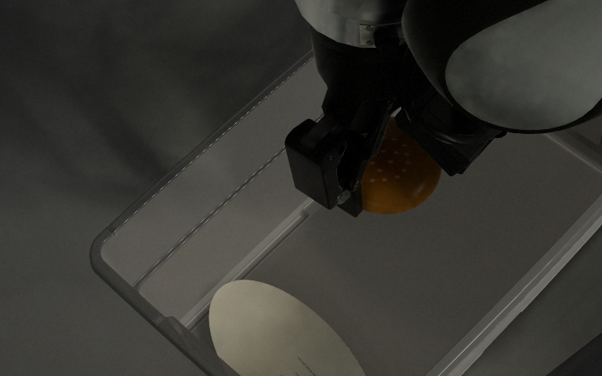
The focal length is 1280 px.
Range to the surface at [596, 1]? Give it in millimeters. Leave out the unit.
465
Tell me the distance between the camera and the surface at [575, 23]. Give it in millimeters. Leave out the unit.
473
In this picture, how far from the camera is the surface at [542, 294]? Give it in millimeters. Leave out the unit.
804
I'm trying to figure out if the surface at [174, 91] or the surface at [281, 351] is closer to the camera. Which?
surface at [281, 351]
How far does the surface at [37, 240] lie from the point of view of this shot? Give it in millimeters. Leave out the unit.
855
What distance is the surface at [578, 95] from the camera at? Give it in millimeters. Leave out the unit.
499
